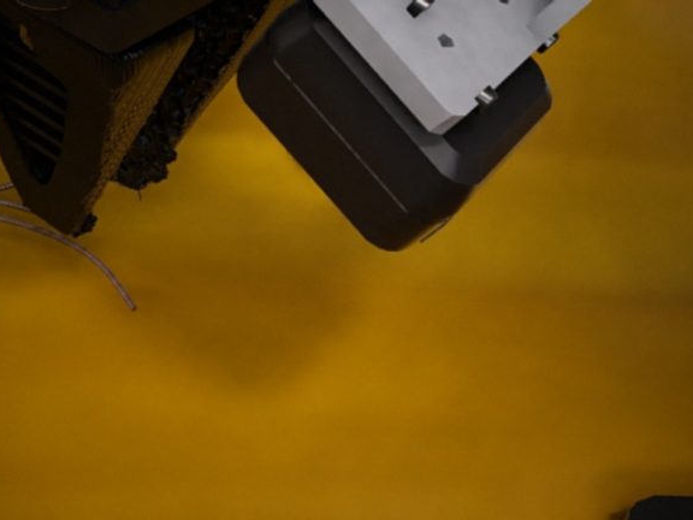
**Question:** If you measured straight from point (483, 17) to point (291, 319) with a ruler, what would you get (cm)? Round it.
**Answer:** 12 centimetres

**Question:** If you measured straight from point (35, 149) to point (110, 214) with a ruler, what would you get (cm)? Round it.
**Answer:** 5 centimetres

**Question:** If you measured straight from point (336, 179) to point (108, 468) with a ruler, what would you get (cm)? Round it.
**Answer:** 10 centimetres

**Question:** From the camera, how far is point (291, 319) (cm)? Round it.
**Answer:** 27 centimetres

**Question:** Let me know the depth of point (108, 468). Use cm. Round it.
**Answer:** 23 centimetres

